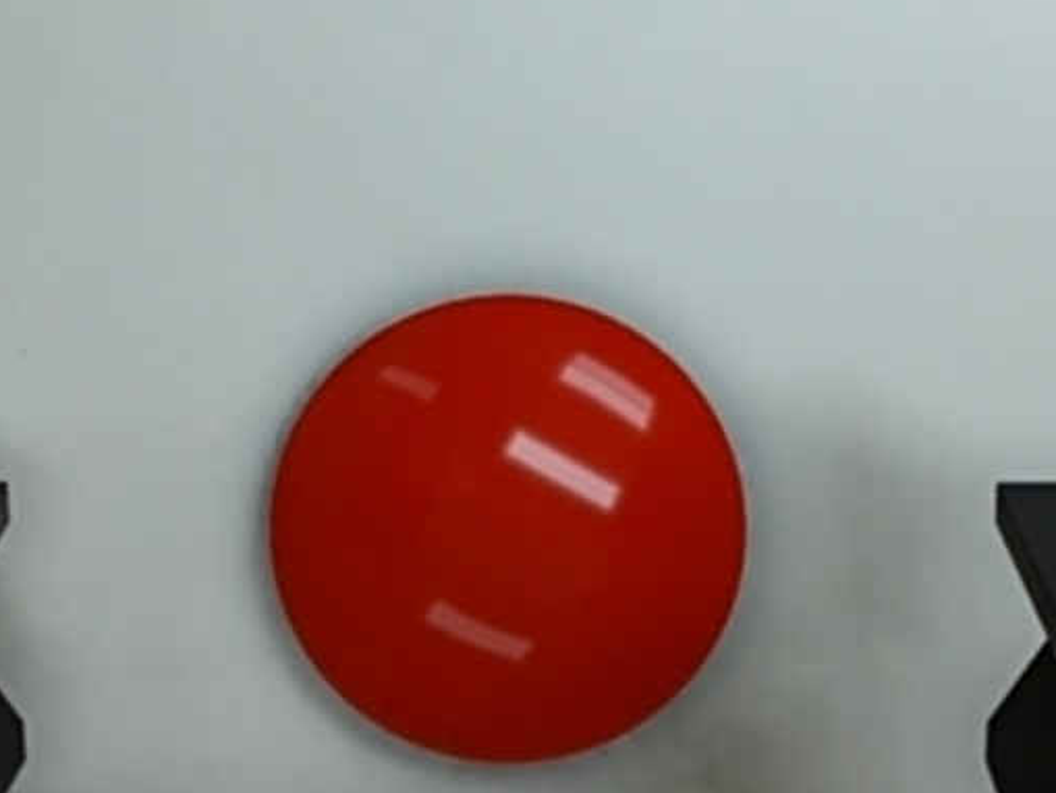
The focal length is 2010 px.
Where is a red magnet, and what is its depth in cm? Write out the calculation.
Pixel: (544, 517)
Edge pixels: (270, 528), (746, 528)
Span in the image = 746 - 270 = 476 px
Actual span ≈ 3.9 cm
Depth = focal length × actual span / span in the image = 2010 × 3.9 / 476 = 16.5 cm
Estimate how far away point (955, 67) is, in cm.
16.6
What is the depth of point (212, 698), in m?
0.169
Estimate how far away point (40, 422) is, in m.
0.167
